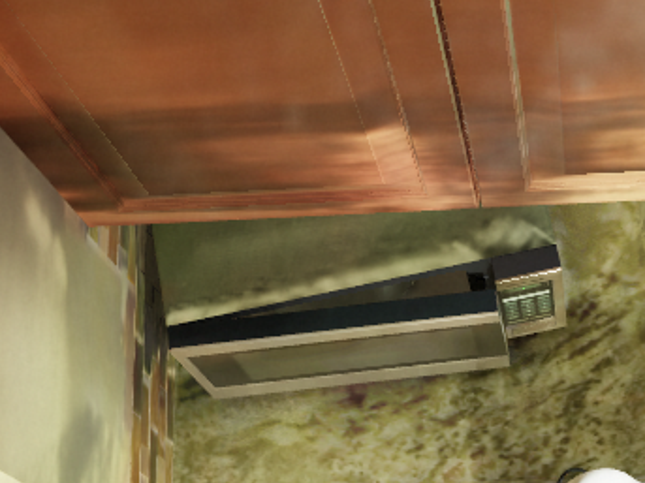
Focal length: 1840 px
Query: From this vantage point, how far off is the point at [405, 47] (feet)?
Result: 5.5
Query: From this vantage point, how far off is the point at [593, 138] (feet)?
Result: 6.3
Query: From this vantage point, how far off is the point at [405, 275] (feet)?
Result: 7.7
